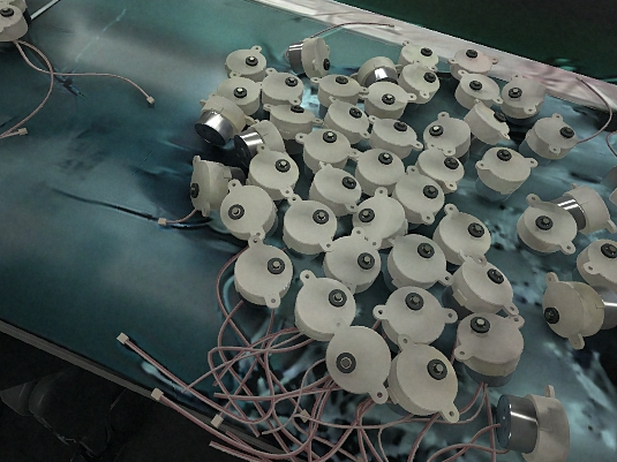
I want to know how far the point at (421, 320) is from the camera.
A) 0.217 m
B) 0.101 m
A

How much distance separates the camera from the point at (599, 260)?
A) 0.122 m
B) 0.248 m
B

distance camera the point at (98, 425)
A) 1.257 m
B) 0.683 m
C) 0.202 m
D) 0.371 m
B

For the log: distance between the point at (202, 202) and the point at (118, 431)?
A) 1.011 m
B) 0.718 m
B

